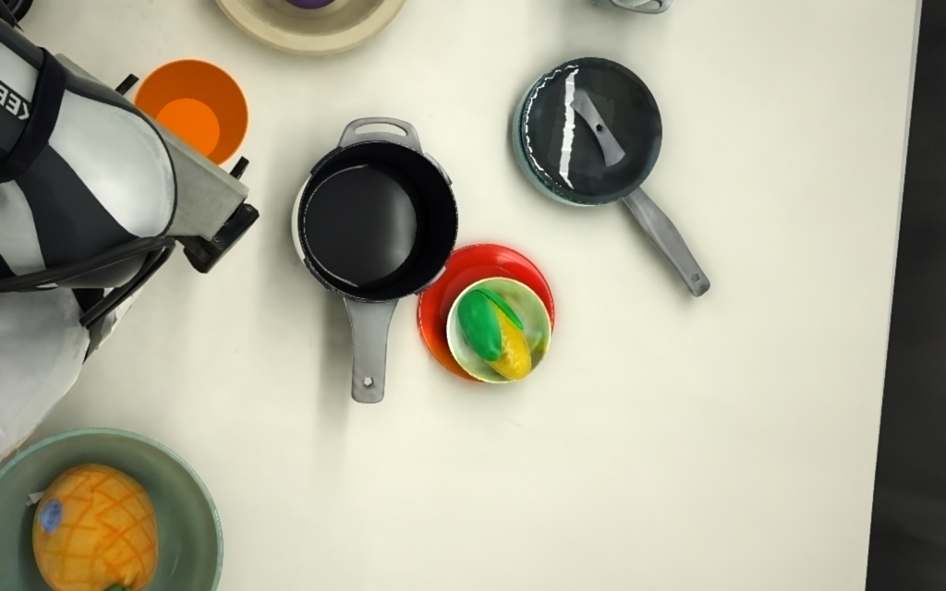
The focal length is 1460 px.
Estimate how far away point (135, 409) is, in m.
1.062
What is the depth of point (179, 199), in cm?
83.1
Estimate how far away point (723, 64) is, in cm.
117.2
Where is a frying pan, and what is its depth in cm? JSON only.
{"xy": [653, 218], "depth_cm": 112.6}
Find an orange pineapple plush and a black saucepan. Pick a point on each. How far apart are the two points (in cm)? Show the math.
Orange pineapple plush: pixel (97, 551), depth: about 96.2 cm
Black saucepan: pixel (363, 213), depth: about 110.0 cm
Gap in the image plane: about 28.4 cm
Depth gap = 110.0 - 96.2 = 13.8 cm
Distance = sqrt(gap in the image plane^2 + depth gap^2) = sqrt(28.4^2 + 13.8^2) = 31.6 cm
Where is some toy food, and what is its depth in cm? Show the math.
Position in the image: (487, 329)
Opposite edges: (466, 294), (527, 375)
Span in pixels = sqrt((527 - 466)^2 + (375 - 294)^2) = 101 px
Actual span: about 7.5 cm
Distance = focal length * actual span / span in pixels = 1460 * 7.5 / 101 = 108.4 cm
